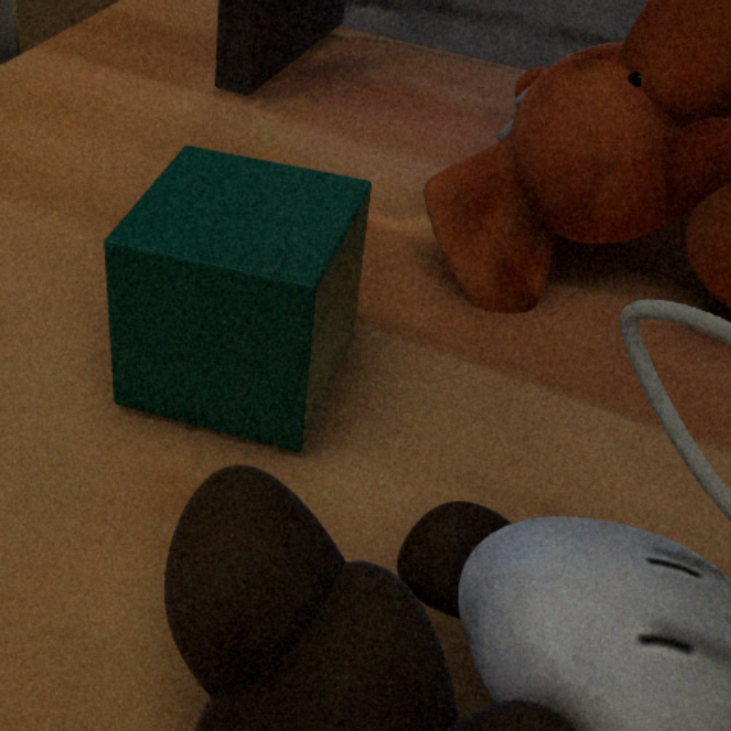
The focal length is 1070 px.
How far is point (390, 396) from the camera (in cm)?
16.3
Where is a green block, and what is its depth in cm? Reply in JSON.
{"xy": [265, 308], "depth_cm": 13.8}
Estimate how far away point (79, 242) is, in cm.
19.5
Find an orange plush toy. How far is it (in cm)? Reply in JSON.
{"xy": [670, 82], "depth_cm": 16.8}
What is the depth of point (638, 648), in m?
0.08
